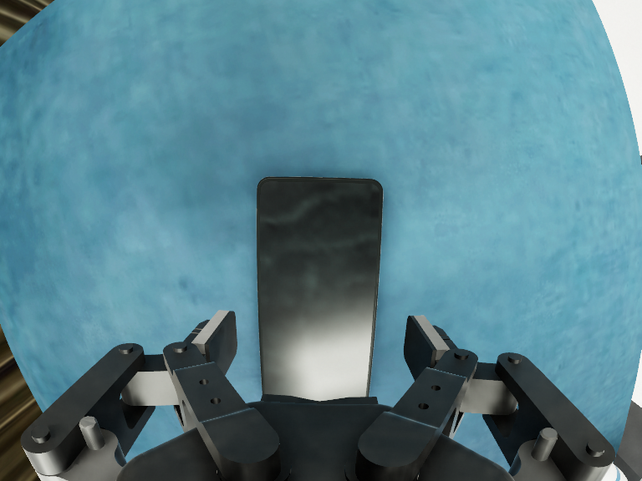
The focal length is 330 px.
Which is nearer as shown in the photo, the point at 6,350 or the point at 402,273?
the point at 402,273

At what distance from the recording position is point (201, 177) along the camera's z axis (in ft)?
0.626

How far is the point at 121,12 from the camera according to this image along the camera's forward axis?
0.563ft

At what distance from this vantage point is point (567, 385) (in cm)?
21.3

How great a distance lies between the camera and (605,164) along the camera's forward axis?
185 millimetres

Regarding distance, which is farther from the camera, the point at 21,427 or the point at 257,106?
the point at 21,427

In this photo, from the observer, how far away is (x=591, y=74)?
0.174 meters

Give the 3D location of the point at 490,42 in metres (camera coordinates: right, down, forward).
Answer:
(0.113, -0.132, 0.174)

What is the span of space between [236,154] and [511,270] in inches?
7.57

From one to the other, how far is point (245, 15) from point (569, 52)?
0.772 feet

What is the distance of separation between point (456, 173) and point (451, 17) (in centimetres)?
10.6

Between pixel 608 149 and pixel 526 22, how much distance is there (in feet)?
0.376

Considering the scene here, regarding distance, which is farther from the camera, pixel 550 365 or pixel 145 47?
pixel 550 365

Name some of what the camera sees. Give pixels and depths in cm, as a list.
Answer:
- smartphone [339, 292]: 19.2 cm

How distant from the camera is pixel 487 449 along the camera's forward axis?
22.2 centimetres

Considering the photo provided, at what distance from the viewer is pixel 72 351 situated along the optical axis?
21.2 cm

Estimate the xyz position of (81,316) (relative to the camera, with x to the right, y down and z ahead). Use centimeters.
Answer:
(-18.6, 5.9, 20.7)

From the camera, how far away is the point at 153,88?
0.182 metres
